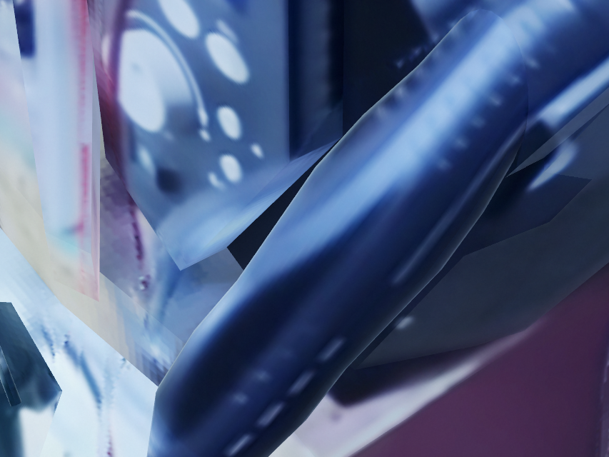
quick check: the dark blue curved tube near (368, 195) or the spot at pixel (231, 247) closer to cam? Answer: The dark blue curved tube near (368, 195).
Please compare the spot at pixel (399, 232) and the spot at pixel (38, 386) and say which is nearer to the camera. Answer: The spot at pixel (399, 232).
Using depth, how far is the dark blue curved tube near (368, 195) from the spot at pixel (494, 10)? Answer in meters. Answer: About 0.047 metres.
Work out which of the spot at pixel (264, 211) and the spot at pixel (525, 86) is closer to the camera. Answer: The spot at pixel (525, 86).
